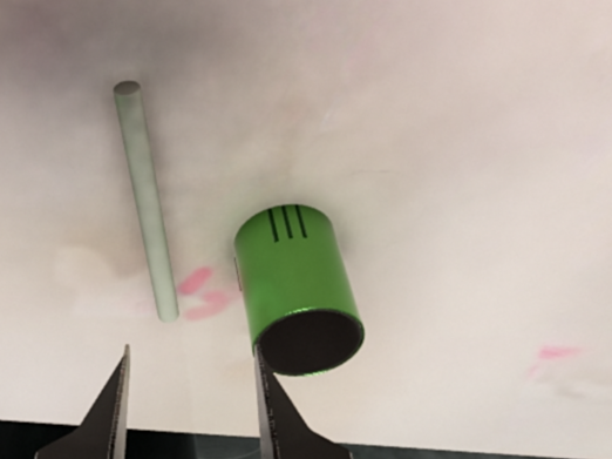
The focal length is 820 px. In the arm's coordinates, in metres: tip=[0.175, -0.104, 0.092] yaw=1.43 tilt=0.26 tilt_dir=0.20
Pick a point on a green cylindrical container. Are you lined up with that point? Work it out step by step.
Green cylindrical container: pixel (291, 269)
Where the gripper would land: (159, 64)
Gap right in the picture ≈ 0.038 m
Gap up in the picture ≈ -0.058 m
Picture right, in the arm's axes = (cos(yaw), sin(yaw)) = (cos(1.43), sin(1.43)) = (0.140, 0.990)
Picture up, in the arm's axes = (-sin(yaw), cos(yaw)) = (-0.990, 0.140)
Move = gap right × picture right + gap up × picture up = 0.038 × (0.140, 0.990) + (-0.058) × (-0.990, 0.140) = (0.063, 0.029) m
Target = tip + move = (0.175, -0.104) + (0.063, 0.029) = (0.238, -0.075) m
Distance to move = √(0.063² + 0.029²) = 0.069 m
Lined up (within 0.02 m)? 0.069 ≥ 0.02, so no
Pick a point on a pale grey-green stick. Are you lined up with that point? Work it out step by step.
Pale grey-green stick: pixel (129, 125)
Where the gripper would land: (159, 64)
Gap right in the picture ≈ -0.009 m
Gap up in the picture ≈ -0.015 m
Picture right, in the arm's axes = (cos(yaw), sin(yaw)) = (cos(1.43), sin(1.43)) = (0.140, 0.990)
Picture up, in the arm's axes = (-sin(yaw), cos(yaw)) = (-0.990, 0.140)
Move = gap right × picture right + gap up × picture up = -0.009 × (0.140, 0.990) + (-0.015) × (-0.990, 0.140) = (0.014, -0.011) m
Target = tip + move = (0.175, -0.104) + (0.014, -0.011) = (0.189, -0.115) m
Distance to move = √(0.014² + (-0.011)²) = 0.018 m
Lined up (within 0.02 m)? 0.018 < 0.02, so yes
